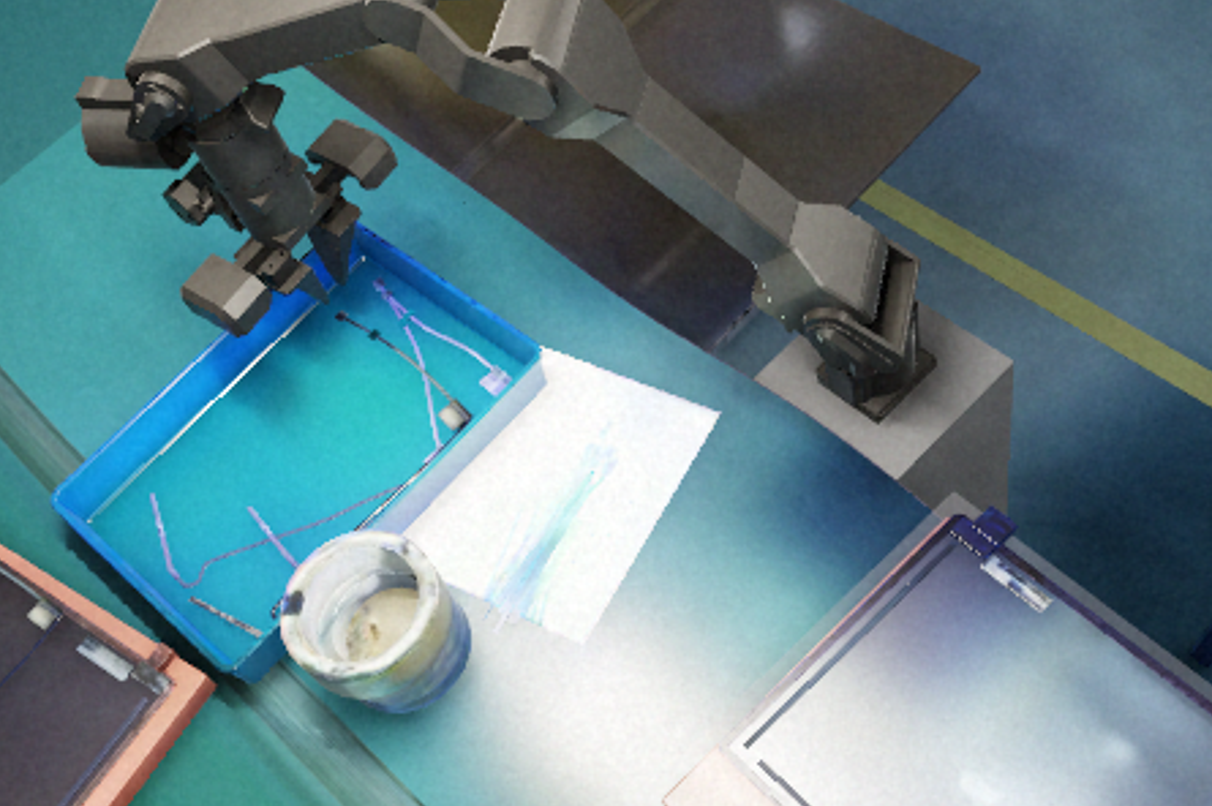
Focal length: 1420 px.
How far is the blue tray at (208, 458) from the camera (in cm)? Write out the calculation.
Actual size ≈ 34.1 cm
Edge pixels: (144, 598), (451, 285)
Size in pixels = √((451 − 144)² + (598 − 285)²) = 438 px
Distance = focal length × actual size ÷ size in pixels = 1420 × 34.1 ÷ 438 = 110.6 cm
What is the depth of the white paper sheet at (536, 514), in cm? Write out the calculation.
Actual size ≈ 20.6 cm
Edge pixels: (485, 601), (619, 376)
Size in pixels = √((619 − 485)² + (601 − 376)²) = 262 px
Distance = focal length × actual size ÷ size in pixels = 1420 × 20.6 ÷ 262 = 111.6 cm
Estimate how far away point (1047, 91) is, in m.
2.089
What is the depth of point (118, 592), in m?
1.110
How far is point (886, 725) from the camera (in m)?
0.903
